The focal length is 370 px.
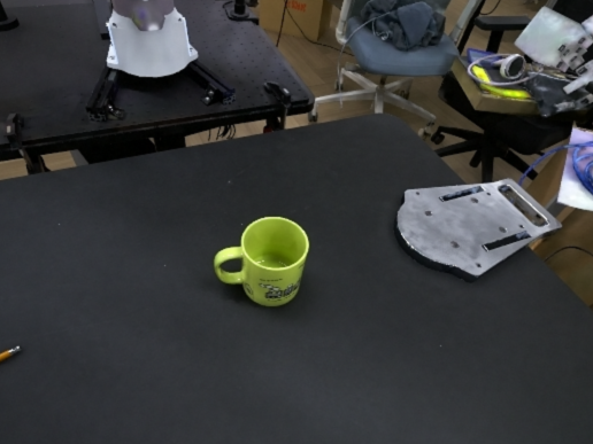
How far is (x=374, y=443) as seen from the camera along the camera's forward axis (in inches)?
16.60

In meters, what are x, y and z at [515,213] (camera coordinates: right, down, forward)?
(0.377, -0.013, 0.661)

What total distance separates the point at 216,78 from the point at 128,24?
0.186 m

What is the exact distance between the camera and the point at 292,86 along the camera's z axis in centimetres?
84.8

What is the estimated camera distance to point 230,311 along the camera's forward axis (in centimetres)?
50.4

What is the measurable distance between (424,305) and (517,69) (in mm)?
1308

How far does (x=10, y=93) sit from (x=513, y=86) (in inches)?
63.07

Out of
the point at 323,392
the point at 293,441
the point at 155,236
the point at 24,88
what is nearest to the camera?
the point at 293,441

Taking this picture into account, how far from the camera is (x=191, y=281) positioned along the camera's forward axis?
52.7cm

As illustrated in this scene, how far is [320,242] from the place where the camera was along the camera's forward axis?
0.599 meters

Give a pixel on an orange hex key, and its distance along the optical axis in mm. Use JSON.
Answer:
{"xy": [7, 355], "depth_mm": 428}

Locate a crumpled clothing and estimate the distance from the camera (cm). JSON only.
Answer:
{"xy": [400, 17], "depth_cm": 166.4}

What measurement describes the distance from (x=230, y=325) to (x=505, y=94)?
1.399m

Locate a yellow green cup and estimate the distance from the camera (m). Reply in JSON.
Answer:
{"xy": [277, 261], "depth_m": 0.558}

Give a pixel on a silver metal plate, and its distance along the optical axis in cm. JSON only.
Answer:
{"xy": [467, 218], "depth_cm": 64.1}

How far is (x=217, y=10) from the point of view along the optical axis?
1073 millimetres

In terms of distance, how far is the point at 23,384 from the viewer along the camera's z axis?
1.362ft

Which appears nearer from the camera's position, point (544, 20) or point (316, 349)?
point (316, 349)

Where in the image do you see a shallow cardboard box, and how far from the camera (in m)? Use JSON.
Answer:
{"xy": [554, 40], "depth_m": 1.474}

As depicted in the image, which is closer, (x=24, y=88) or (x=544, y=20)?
(x=24, y=88)

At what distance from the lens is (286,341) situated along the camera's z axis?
48.6 cm

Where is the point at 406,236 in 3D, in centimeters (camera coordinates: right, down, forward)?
(17.3, 2.4, 59.9)
